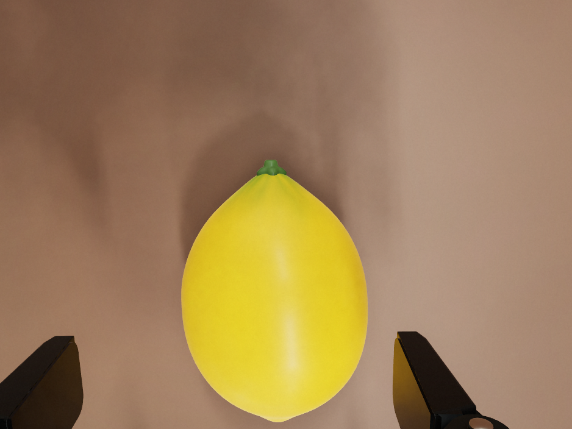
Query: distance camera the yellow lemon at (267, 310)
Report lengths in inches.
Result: 6.6 inches.
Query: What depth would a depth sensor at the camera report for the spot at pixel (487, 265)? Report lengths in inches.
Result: 9.0 inches.
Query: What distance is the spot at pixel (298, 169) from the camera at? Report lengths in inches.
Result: 8.7 inches.
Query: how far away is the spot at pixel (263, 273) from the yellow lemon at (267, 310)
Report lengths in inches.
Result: 0.4 inches.
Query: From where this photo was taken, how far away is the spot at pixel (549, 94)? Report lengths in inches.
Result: 8.4 inches.
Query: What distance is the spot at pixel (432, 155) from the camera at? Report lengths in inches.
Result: 8.6 inches.
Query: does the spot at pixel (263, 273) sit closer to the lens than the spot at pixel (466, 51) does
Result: Yep.
